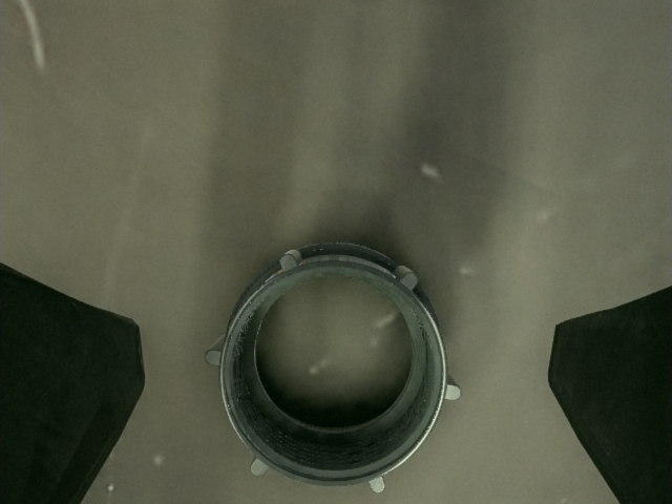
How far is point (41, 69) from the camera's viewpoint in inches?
5.64

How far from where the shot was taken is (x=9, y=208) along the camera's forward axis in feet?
0.48

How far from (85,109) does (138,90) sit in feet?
0.05

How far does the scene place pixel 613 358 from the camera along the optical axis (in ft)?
0.26

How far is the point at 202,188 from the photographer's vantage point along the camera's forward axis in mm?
145

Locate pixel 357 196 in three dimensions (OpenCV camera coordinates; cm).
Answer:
(0.6, -1.5, 14.5)

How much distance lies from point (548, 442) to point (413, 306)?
0.07 meters

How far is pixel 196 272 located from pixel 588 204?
111mm

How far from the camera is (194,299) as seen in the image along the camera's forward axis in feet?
0.48

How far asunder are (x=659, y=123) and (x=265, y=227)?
0.11 meters

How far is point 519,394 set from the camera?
0.15 m

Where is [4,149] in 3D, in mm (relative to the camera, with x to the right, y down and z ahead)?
(-92, -28, 145)

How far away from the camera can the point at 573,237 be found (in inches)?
5.73

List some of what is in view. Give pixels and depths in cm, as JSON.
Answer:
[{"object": "dark grey pipe ring", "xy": [376, 448], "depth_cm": 12.5}]

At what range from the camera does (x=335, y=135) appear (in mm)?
144
